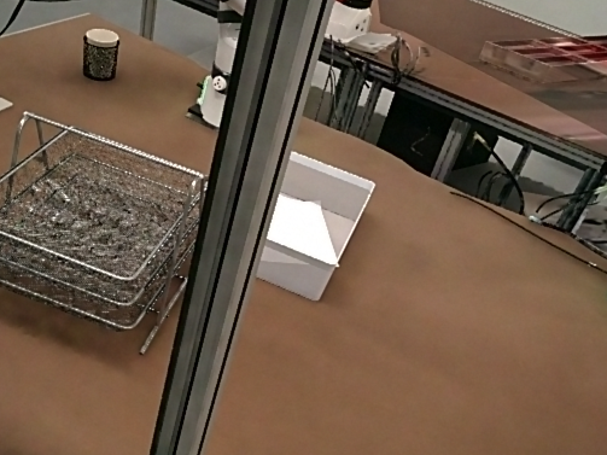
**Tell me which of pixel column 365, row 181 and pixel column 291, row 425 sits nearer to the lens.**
pixel column 291, row 425

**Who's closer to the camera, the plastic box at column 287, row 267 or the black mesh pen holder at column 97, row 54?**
the plastic box

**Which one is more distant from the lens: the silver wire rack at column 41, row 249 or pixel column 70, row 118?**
pixel column 70, row 118

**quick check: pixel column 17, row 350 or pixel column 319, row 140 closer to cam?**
pixel column 17, row 350

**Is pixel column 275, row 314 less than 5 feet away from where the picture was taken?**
yes

